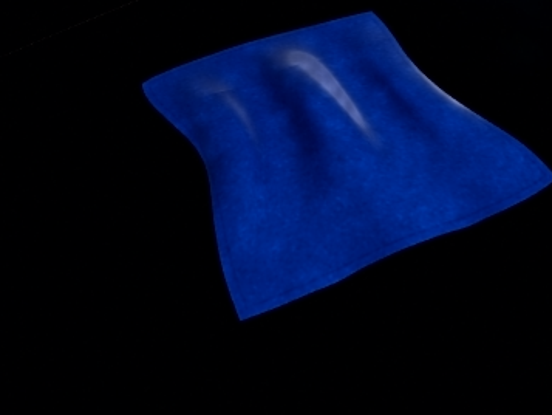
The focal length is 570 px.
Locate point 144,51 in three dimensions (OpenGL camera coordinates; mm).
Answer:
(-96, 110, -390)

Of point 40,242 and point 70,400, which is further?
point 40,242

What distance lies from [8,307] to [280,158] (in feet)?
0.51

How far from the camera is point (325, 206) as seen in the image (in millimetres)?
270

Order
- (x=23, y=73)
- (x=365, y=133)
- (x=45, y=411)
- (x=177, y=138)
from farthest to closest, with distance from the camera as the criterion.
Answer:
(x=23, y=73), (x=177, y=138), (x=365, y=133), (x=45, y=411)

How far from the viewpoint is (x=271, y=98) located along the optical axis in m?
0.33

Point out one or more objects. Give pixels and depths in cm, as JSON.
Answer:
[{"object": "blue cloth", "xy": [313, 209], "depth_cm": 27.0}]

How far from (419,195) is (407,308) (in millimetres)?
61

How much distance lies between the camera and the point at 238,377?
0.22 meters

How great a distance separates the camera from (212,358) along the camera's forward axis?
0.742ft

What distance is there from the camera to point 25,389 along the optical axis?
0.715 feet

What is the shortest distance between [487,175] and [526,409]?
0.12 meters

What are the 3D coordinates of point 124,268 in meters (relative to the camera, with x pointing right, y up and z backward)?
(-0.071, -0.029, -0.259)

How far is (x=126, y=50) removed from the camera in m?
0.40

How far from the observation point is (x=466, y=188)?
26.5 centimetres

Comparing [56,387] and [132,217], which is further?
[132,217]

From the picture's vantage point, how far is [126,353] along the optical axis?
0.23 meters

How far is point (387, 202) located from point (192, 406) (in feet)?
0.42
